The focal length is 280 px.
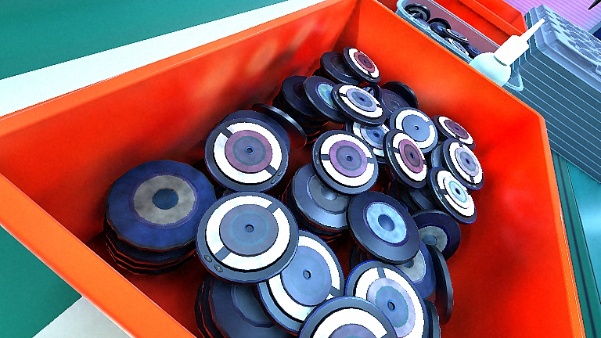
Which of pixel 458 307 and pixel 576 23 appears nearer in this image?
pixel 458 307

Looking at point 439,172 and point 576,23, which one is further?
point 576,23

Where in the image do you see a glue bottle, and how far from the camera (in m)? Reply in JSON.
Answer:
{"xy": [500, 59], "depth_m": 0.360}

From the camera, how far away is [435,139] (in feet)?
0.86

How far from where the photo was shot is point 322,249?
0.15 metres

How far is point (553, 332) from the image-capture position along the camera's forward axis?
0.13 m

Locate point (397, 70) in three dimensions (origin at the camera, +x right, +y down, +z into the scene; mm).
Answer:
(104, -106, 302)

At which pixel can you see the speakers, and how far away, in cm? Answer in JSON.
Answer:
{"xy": [144, 237], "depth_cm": 12.8}

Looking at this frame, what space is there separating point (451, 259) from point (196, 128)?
0.22 metres

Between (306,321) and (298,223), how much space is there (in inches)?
2.46

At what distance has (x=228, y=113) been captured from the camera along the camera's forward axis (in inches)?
7.80

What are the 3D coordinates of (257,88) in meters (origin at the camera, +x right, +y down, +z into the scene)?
(-0.033, -0.060, 0.212)

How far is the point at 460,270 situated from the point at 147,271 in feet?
0.69

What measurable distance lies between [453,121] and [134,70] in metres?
0.29

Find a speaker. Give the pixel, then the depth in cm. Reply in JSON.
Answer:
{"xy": [358, 67], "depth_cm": 27.7}

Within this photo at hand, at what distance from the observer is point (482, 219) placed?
0.752ft

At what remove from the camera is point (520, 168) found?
0.762 feet

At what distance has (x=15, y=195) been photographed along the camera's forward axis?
0.239ft

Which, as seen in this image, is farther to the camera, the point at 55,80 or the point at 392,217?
the point at 55,80

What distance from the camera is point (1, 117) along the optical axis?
3.26 inches
